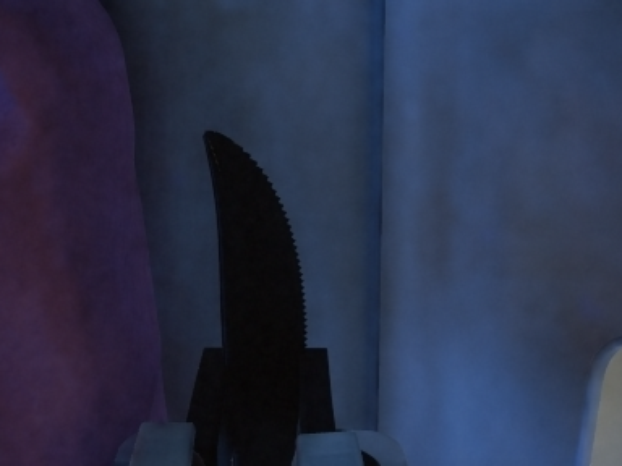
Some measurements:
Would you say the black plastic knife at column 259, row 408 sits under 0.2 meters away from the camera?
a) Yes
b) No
a
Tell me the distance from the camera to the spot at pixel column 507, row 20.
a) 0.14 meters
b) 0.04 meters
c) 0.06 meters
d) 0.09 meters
a
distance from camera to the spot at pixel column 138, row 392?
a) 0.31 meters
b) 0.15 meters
b
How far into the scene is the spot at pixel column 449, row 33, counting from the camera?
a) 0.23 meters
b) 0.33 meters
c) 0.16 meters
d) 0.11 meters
c
